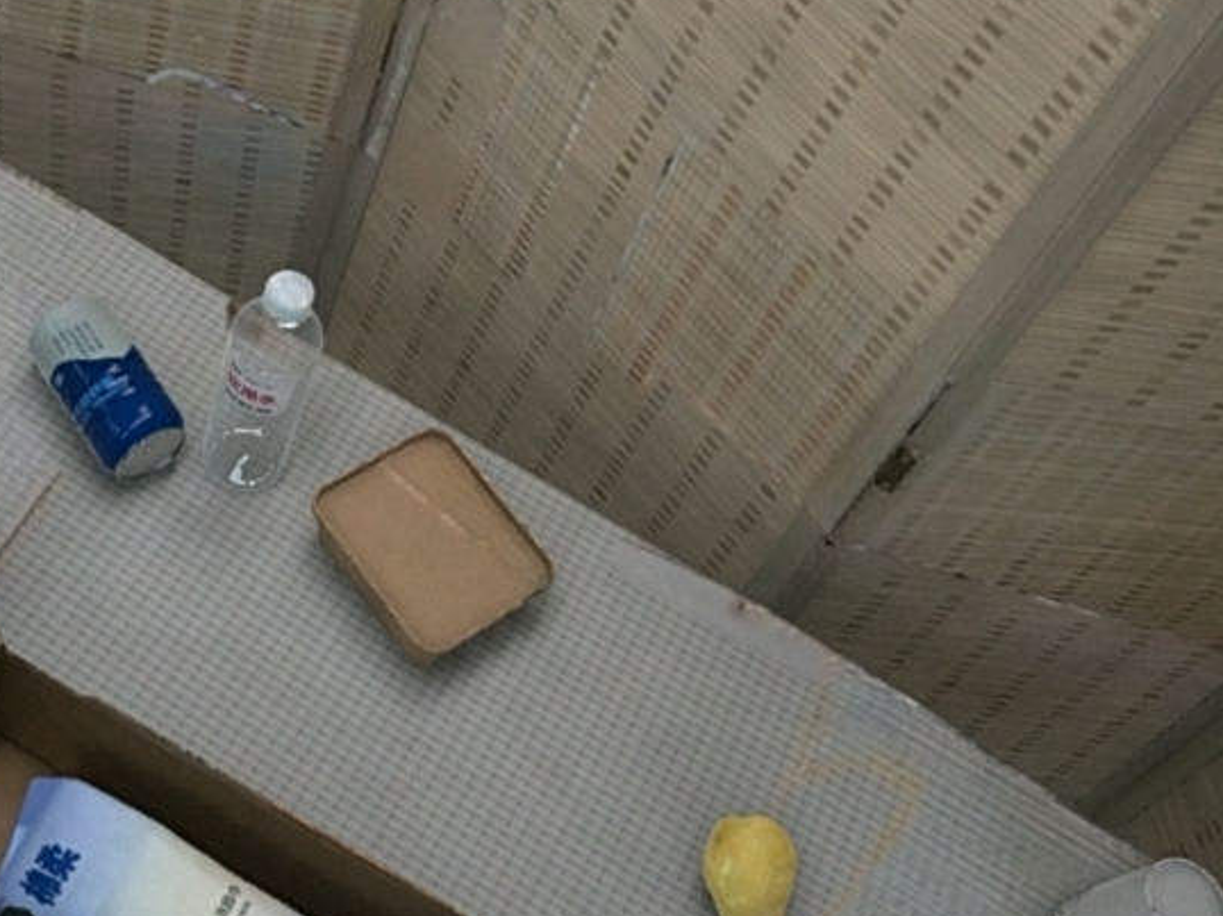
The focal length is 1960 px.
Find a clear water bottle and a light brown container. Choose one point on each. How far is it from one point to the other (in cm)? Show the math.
Clear water bottle: pixel (278, 394), depth: about 125.7 cm
Light brown container: pixel (439, 558), depth: about 131.0 cm
Offset in the image plane: about 15.5 cm
Depth offset = 131.0 - 125.7 = 5.3 cm
Straight-line distance = sqrt(offset in the image plane^2 + depth offset^2) = sqrt(15.5^2 + 5.3^2) = 16.4 cm
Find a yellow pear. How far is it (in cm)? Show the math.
Location: (739, 889)
Edge pixels: (704, 877), (790, 895)
Apparent span = sqrt((790 - 704)^2 + (895 - 877)^2) = 88 px
Actual span: about 5.4 cm
Distance from the camera = focal length * actual span / apparent span = 1960 * 5.4 / 88 = 120.3 cm
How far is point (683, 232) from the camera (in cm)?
145.2
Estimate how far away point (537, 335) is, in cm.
166.4
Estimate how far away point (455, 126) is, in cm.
162.7
